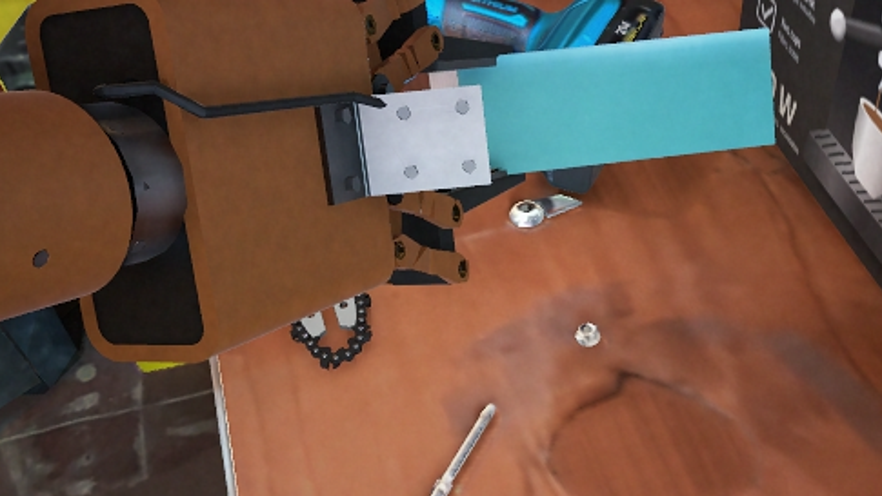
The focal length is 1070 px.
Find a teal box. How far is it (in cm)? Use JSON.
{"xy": [697, 69], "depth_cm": 41.7}
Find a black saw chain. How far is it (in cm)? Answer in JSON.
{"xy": [313, 342], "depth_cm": 54.7}
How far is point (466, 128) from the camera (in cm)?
29.2
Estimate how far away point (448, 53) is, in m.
0.362
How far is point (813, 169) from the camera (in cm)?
60.4
